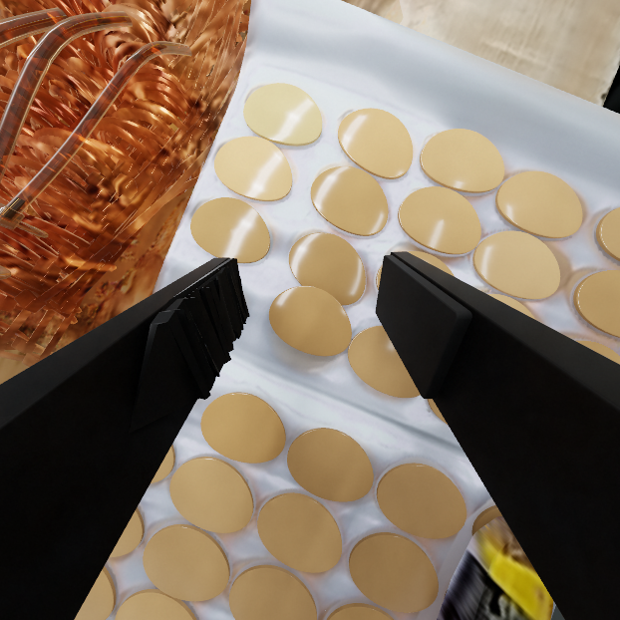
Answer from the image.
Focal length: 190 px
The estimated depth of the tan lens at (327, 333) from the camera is 0.109 metres.
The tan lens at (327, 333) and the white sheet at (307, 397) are 0.042 metres apart.
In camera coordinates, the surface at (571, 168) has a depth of 0.114 metres.
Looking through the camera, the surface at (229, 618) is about 0.110 metres away.
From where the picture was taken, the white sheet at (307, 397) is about 0.117 metres away.
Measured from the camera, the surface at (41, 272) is 0.116 metres away.
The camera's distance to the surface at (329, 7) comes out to 0.106 metres.
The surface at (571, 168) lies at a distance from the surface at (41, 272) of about 0.320 metres.
